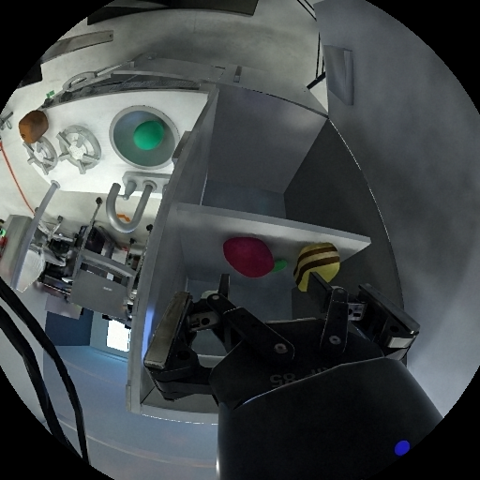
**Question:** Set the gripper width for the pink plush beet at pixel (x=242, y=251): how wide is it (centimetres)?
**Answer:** about 5.8 cm

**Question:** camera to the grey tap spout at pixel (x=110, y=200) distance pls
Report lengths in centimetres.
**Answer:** about 27.9 cm

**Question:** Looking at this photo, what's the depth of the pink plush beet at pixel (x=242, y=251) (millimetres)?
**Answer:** about 177 mm

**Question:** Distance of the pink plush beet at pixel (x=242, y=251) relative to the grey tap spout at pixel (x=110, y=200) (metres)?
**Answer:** about 0.274 m

